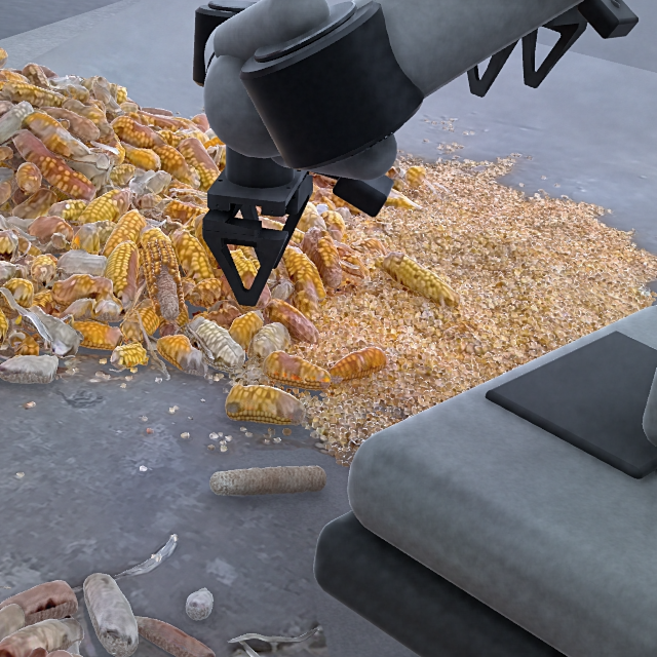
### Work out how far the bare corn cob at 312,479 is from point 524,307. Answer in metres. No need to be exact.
About 0.5 meters.

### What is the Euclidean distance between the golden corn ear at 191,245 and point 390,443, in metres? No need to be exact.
About 0.6 meters.

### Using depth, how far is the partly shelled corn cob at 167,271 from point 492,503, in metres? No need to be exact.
About 0.7 meters.

